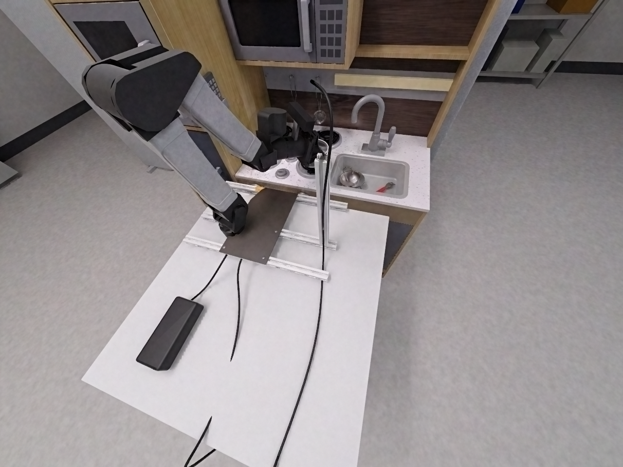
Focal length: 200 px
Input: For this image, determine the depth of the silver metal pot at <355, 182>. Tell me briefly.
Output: That's 79 cm.
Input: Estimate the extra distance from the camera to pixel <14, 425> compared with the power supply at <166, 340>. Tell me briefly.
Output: 48 cm more distance.
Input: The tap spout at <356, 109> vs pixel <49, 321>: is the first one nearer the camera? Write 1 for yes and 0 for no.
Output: 1
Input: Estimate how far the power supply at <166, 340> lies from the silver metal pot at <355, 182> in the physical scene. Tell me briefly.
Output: Roughly 73 cm in a straight line.
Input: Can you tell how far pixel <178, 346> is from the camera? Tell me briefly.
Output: It's 41 cm away.
